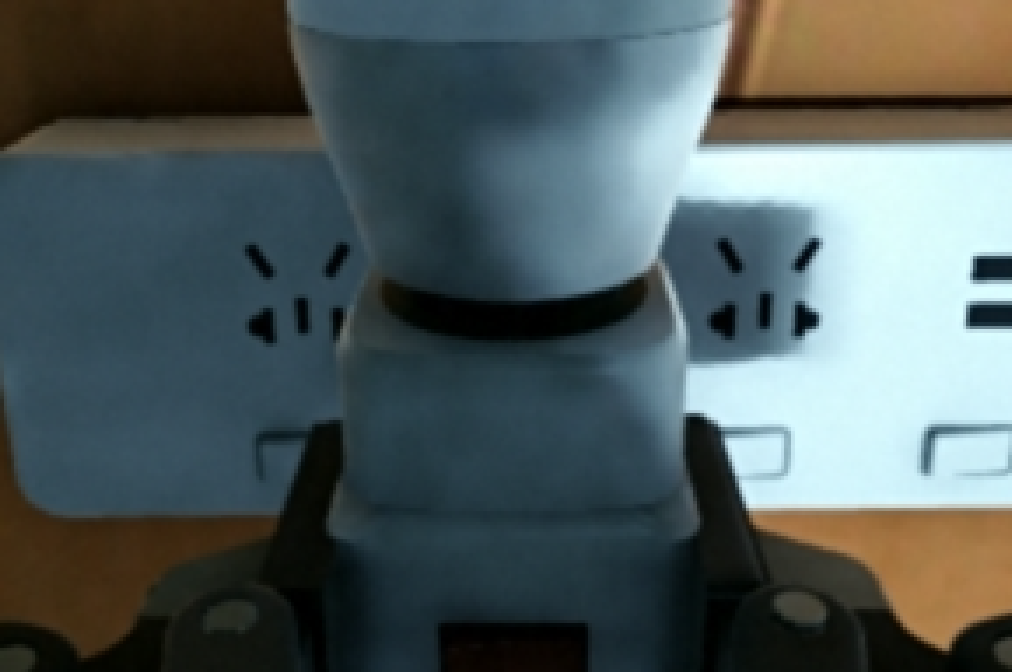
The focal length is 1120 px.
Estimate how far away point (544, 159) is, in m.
0.11
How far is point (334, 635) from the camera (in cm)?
11.8
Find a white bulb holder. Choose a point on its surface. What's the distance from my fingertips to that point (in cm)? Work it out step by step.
Where the fingertips would meet: at (515, 477), depth ~ 15.1 cm
White bulb holder: at (502, 516), depth ~ 11.8 cm
Ahead = object depth - fingertip depth = 11.8 - 15.1 = -3.3 cm
Right of the fingertips ~ -0.1 cm
Down from the fingertips ~ -0.3 cm
Distance = sqrt(ahead**2 + right**2 + down**2) = sqrt((-3.3)**2 + (-0.1)**2 + (-0.3)**2) = 3.3 cm
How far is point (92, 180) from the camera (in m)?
0.19
